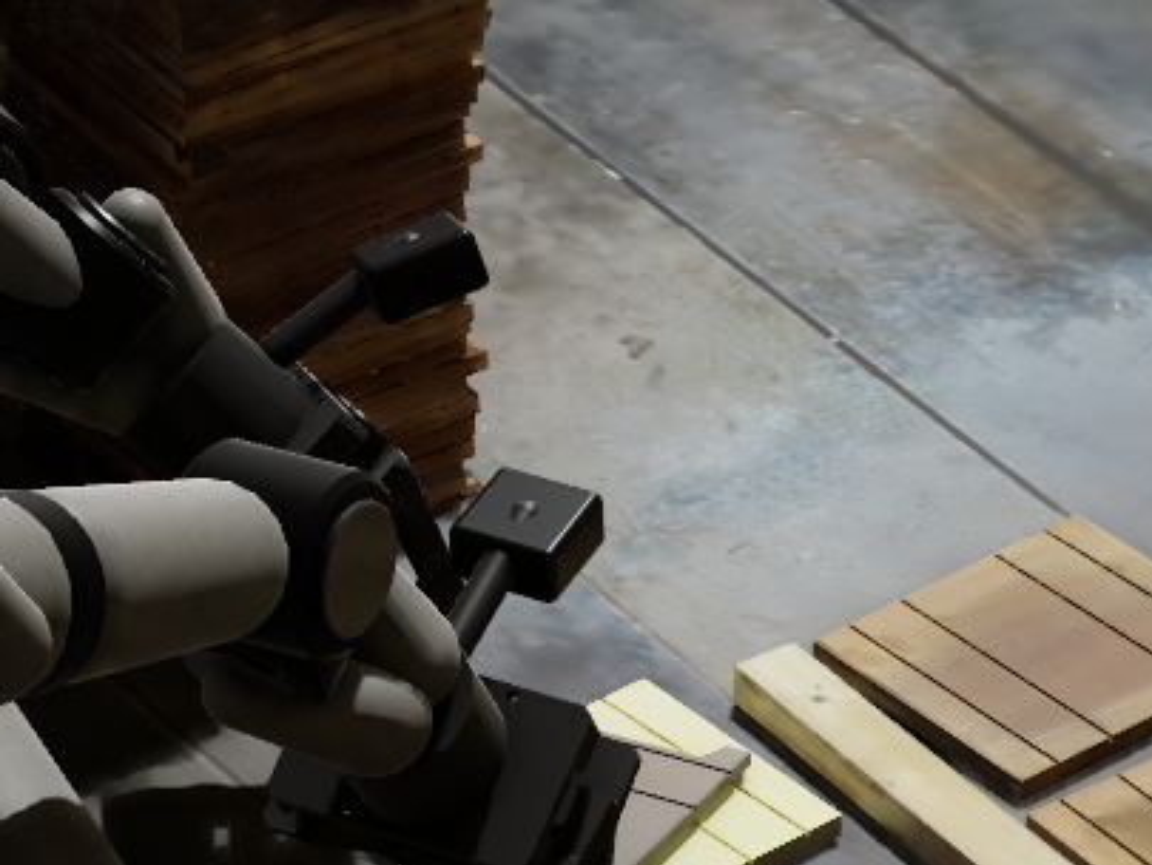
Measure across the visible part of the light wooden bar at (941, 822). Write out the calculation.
Physical span ≈ 3.3 cm
Endpoints: (916, 853), (972, 785)
Span in pixels = √((972 − 916)² + (853 − 785)²) = 88 px
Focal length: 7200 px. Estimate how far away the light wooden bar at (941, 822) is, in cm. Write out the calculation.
Depth = focal length × physical span ÷ span in pixels = 7200 × 3.3 ÷ 88 = 270.0 cm
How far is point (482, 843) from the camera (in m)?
2.47
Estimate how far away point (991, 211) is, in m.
3.00
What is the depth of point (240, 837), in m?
2.62
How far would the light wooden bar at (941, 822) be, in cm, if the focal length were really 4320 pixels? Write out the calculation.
Depth = focal length × physical span ÷ span in pixels = 4320 × 3.3 ÷ 88 = 162.0 cm
